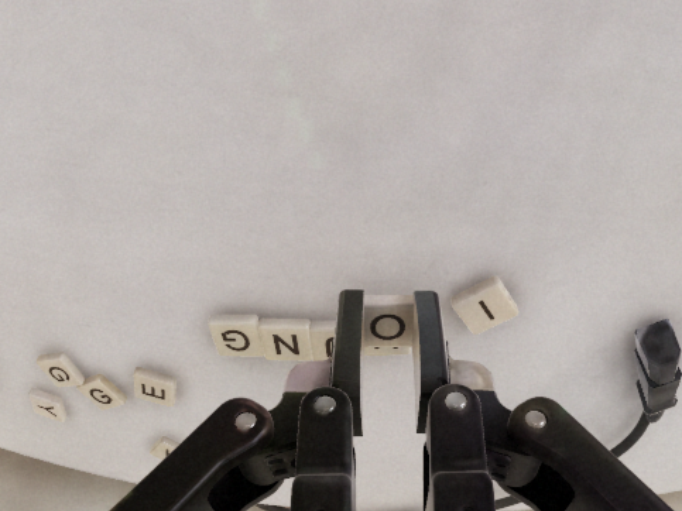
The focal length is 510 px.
Question: How far away does the black power cable at (653, 343) sit from the point where this was shot?
(A) 2 centimetres (B) 4 centimetres (C) 18 centimetres (D) 8 centimetres
Answer: (C)

Question: From the camera, how far is pixel (232, 227)?
(A) 11 centimetres (B) 7 centimetres (C) 17 centimetres (D) 26 centimetres
Answer: (C)

Question: Of the two, pixel (223, 219) and pixel (397, 367), which is closest to the camera?
(A) pixel (397, 367) (B) pixel (223, 219)
Answer: (B)

Question: Estimate how far from the lens pixel (503, 242) is.
(A) 60 centimetres (B) 9 centimetres (C) 32 centimetres (D) 17 centimetres
Answer: (D)

Question: How much distance lies between the black power cable at (653, 343) and pixel (562, 155), point to point?
(A) 20 centimetres (B) 9 centimetres (C) 4 centimetres
Answer: (B)

Question: Guess how far pixel (516, 127) is from the lens.
(A) 2 centimetres (B) 14 centimetres (C) 7 centimetres (D) 3 centimetres
Answer: (B)

Question: what depth is pixel (562, 155) at
(A) 10 centimetres (B) 15 centimetres (C) 7 centimetres
Answer: (B)

Question: What's the distance between pixel (339, 102) and pixel (503, 242)?
(A) 16 centimetres (B) 34 centimetres (C) 7 centimetres
Answer: (C)

